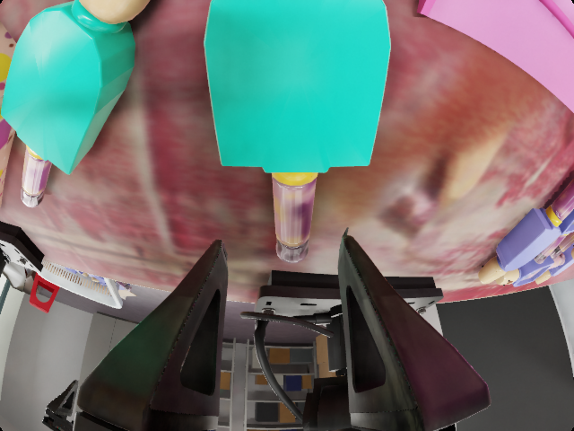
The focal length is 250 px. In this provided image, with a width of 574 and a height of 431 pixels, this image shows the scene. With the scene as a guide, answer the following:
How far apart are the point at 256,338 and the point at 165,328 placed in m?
0.18

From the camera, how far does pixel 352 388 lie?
0.07m

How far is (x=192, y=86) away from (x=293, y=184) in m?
0.06

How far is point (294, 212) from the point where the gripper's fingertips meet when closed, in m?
0.02

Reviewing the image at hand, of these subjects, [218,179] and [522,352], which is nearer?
[218,179]

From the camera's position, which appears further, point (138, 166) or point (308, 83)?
point (138, 166)

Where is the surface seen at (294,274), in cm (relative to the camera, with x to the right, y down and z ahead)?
(0.7, 5.1, 21.1)

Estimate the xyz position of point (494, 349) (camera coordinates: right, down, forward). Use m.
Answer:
(1.289, 0.832, 0.971)

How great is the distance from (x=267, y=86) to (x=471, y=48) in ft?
0.30

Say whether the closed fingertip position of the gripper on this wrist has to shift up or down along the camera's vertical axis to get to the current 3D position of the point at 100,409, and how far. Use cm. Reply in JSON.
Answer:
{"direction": "down", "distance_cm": 2.6}

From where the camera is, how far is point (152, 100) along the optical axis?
0.09m

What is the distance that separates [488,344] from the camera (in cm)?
103.5

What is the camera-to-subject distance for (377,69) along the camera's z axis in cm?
6.1

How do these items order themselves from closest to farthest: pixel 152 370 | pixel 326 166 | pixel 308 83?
pixel 152 370
pixel 308 83
pixel 326 166

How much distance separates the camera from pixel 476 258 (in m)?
0.21

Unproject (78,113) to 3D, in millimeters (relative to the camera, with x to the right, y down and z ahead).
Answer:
(-81, -39, 65)

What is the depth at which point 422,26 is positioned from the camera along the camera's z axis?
0.217 ft

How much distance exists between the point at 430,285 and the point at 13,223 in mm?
493

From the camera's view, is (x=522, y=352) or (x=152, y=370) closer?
(x=152, y=370)

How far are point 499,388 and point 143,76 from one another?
1.89 meters

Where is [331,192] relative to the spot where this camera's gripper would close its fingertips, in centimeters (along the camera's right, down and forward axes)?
(2.7, -2.6, 3.8)

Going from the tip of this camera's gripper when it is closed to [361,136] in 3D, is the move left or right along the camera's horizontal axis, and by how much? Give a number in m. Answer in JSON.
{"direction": "right", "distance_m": 0.028}

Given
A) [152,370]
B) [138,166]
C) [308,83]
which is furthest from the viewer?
[138,166]

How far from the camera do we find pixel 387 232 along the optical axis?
16.8 cm

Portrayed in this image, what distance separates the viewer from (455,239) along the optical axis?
180 millimetres

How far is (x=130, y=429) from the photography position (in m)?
0.03

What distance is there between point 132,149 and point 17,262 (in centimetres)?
31.7
